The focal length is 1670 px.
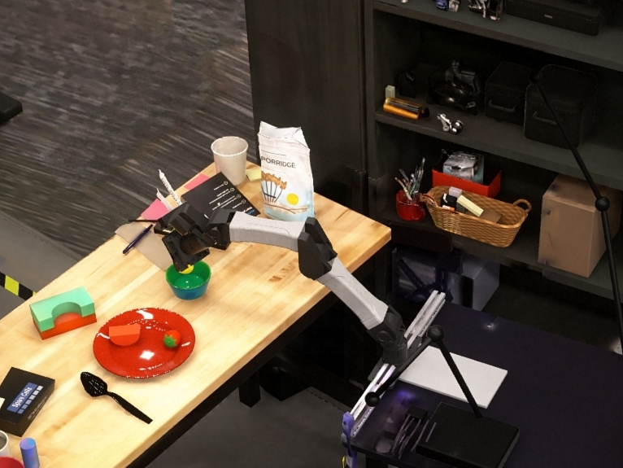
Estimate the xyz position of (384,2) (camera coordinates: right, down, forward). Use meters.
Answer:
(0.196, -0.623, 4.493)

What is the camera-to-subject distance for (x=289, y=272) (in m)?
4.438

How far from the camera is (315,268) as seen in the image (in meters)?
4.094

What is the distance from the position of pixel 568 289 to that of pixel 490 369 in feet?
3.238

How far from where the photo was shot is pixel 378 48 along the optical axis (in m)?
4.634

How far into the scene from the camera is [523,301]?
5200mm

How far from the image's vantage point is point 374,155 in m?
4.838

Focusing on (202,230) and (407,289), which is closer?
(202,230)

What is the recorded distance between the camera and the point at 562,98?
4.480m

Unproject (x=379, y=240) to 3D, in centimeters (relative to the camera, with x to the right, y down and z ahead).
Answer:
(18.4, 1.8, 453.4)

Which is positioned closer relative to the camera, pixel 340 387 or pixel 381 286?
pixel 381 286

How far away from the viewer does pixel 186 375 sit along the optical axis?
415.3 cm

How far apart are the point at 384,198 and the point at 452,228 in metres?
0.235

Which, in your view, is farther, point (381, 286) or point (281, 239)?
point (381, 286)

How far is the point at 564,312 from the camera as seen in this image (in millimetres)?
5153

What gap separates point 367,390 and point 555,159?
86.0 centimetres

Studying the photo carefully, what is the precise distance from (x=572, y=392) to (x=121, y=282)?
121.1 centimetres
